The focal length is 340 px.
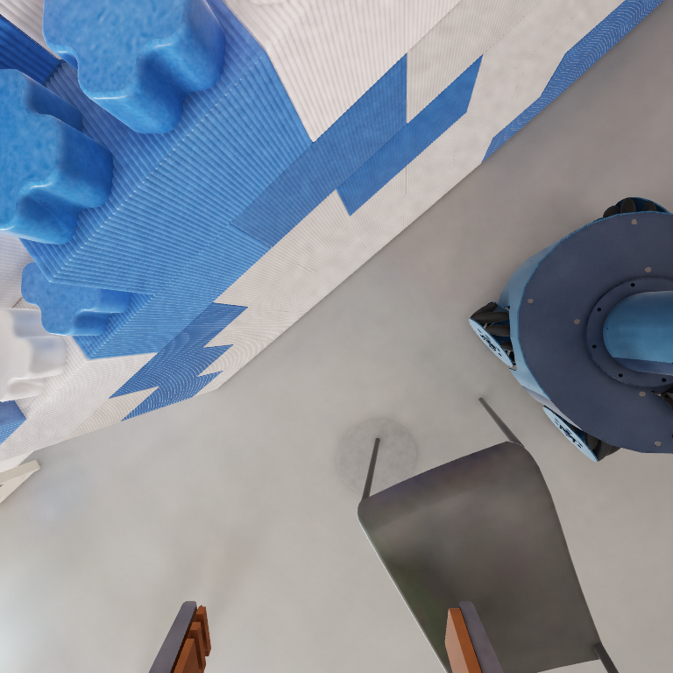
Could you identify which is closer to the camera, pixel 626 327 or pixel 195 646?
pixel 195 646

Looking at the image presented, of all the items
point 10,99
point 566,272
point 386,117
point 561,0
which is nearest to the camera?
point 10,99

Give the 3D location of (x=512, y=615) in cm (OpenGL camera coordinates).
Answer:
(36.4, -57.8, -70.9)

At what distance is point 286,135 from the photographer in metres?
0.393

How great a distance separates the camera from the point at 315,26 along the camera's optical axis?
303 mm

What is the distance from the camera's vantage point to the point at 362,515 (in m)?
0.782

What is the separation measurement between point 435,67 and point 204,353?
0.734m

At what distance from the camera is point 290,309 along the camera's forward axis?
1.052 m

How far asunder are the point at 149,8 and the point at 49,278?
10.00 inches

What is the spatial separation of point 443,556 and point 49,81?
3.163ft

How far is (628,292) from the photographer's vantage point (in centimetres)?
78.8

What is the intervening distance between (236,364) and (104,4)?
1.000 m

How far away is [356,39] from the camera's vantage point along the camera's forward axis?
1.133 feet

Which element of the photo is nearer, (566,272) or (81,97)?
(81,97)

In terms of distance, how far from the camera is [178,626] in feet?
0.298

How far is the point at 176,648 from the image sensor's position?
0.086 metres

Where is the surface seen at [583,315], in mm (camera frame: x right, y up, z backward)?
(589, 49, -817)
